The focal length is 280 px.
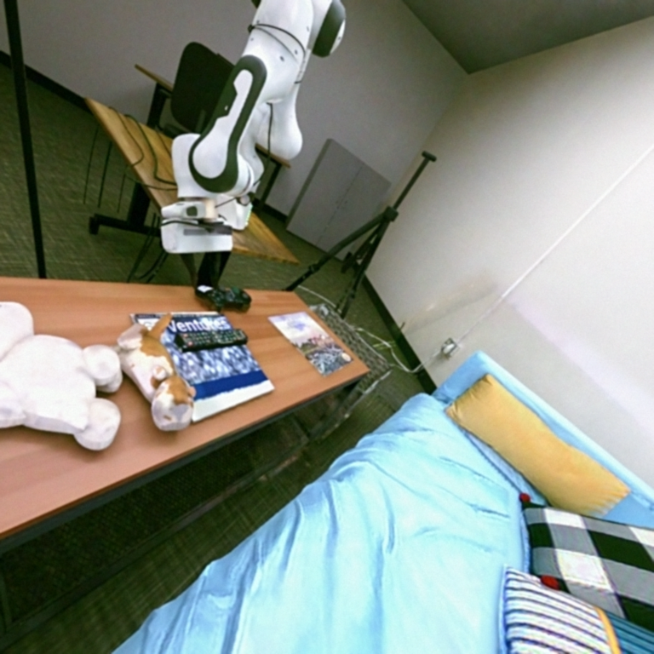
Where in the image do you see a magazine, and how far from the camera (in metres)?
[297,333], 0.895 metres

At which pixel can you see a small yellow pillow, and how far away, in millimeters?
(508,440), 969 millimeters

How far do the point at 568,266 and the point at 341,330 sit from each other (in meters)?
1.382

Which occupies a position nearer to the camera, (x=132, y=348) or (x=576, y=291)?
(x=132, y=348)

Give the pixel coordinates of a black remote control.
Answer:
[220,336]

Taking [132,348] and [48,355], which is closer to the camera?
[48,355]

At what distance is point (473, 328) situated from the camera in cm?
202.9

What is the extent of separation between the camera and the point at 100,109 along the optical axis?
1.261 meters

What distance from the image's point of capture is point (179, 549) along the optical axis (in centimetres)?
71.1

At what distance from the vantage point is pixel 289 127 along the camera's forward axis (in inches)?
34.34

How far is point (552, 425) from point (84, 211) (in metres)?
2.508

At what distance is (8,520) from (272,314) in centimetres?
68.2

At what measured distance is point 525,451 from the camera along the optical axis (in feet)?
3.098

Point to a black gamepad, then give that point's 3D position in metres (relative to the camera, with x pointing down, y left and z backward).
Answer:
(231, 298), at (-0.080, 0.267, -0.785)

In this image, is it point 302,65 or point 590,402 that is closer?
point 302,65

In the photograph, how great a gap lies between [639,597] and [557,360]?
1178 millimetres

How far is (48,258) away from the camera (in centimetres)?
121.4

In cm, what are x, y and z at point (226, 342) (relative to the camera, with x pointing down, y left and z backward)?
(3.6, 22.9, -64.5)

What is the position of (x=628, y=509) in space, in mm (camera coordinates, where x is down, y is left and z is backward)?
(588, -972, -906)

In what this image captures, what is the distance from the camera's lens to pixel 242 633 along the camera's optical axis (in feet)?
1.108

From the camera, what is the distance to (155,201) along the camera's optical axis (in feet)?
2.874
